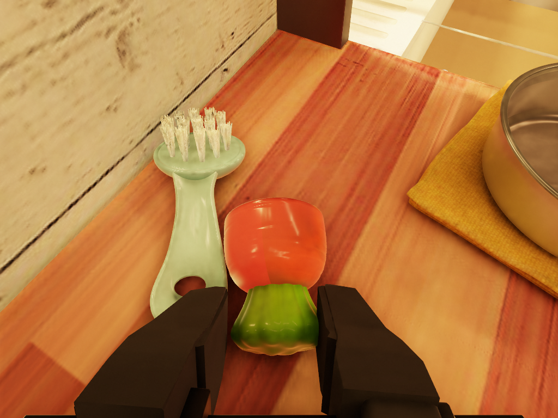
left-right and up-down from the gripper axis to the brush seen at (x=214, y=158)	Left: 28 mm, then up: 41 mm.
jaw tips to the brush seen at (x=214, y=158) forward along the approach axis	54 mm.
